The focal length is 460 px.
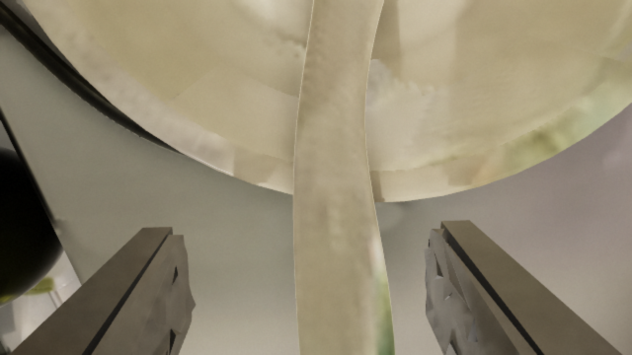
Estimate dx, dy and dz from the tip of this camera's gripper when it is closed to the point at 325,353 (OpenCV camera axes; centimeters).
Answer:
(0.3, 1.8, 1.5)

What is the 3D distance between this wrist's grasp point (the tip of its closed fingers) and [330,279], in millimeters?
19

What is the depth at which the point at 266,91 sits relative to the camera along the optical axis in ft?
0.40

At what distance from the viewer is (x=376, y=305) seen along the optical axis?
0.288 feet

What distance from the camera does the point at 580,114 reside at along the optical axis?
0.10 metres

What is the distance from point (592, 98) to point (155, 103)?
0.09 m

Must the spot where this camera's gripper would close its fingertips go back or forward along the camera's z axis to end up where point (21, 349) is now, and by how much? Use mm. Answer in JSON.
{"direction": "back", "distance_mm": 29}

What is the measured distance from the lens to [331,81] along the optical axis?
102 mm

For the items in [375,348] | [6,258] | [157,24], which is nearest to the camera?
[375,348]

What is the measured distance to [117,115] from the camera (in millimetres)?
143

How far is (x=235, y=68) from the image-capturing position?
0.12 metres

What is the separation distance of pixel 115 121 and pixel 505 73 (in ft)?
0.38

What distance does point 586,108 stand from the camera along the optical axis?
0.10 m

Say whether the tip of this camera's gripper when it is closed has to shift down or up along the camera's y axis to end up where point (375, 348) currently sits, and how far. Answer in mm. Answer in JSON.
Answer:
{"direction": "down", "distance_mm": 17}

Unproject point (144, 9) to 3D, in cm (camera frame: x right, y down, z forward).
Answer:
(-4.1, -4.0, 11.1)

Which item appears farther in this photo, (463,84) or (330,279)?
(463,84)

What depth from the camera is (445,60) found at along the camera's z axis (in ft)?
0.43

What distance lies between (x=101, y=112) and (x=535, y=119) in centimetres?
12.3

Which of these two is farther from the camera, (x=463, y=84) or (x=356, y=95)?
(x=463, y=84)

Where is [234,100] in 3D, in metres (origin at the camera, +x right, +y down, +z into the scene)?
(-0.020, -0.019, 0.112)

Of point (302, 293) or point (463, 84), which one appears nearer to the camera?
point (302, 293)

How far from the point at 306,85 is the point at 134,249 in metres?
0.06

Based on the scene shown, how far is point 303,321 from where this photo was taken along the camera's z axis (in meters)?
0.09

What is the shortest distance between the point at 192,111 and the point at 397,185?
0.05m

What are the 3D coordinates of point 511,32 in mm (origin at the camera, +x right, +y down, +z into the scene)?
(53, -40, 126)

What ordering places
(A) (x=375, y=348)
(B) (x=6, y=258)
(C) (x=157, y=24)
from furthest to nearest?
(B) (x=6, y=258) > (C) (x=157, y=24) > (A) (x=375, y=348)

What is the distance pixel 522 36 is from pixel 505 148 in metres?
0.04
